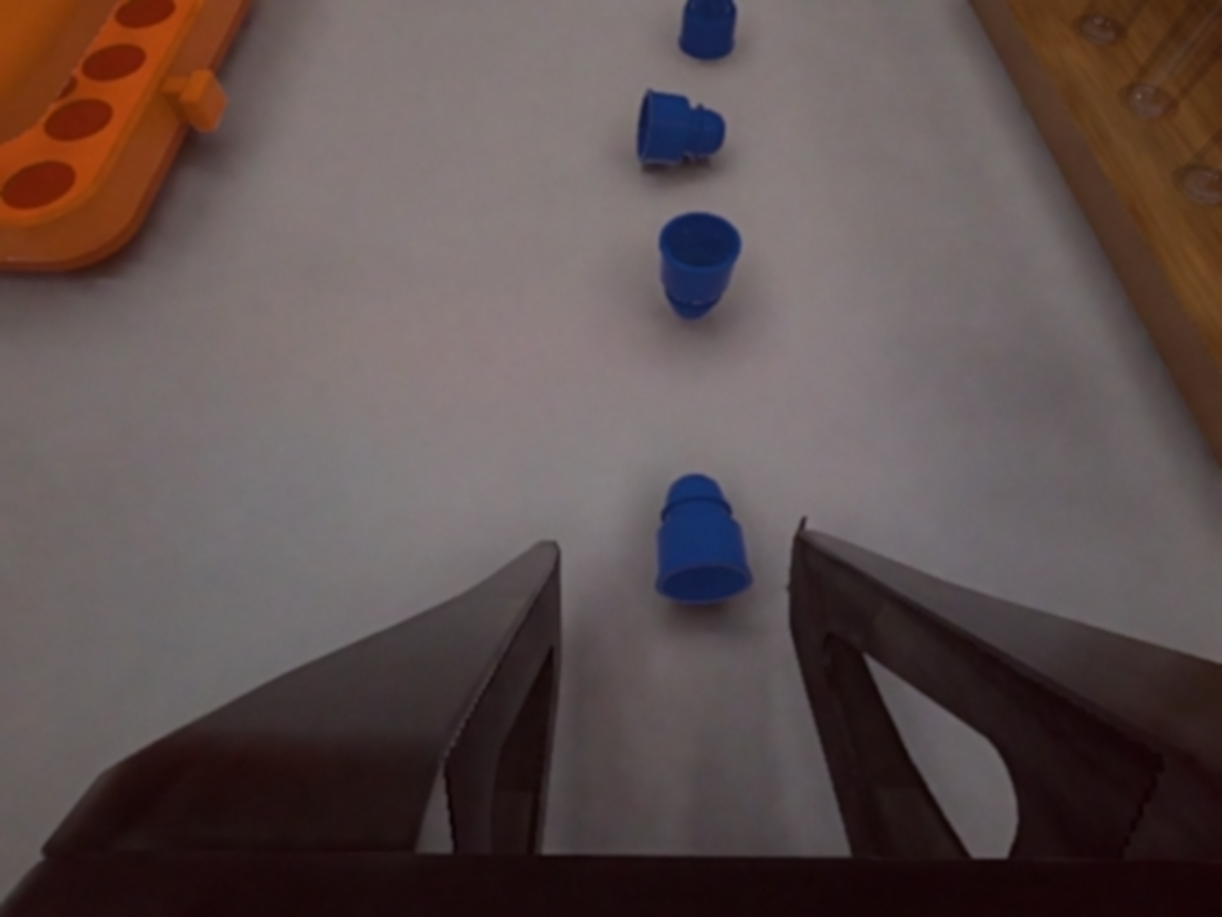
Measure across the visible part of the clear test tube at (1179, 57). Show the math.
True span: about 1.2 cm
Edge pixels: (1159, 42), (1202, 75)
Span in pixels = sqrt((1202 - 1159)^2 + (75 - 42)^2) = 54 px
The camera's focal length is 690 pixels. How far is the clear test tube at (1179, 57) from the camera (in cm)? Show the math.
Distance from the camera = focal length * true span / span in pixels = 690 * 1.2 / 54 = 15.3 cm
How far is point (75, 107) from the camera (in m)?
0.17
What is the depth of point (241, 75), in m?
0.20
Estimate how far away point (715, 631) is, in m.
0.12
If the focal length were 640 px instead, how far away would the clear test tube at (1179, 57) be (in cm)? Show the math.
Distance from the camera = focal length * true span / span in pixels = 640 * 1.2 / 54 = 14.2 cm
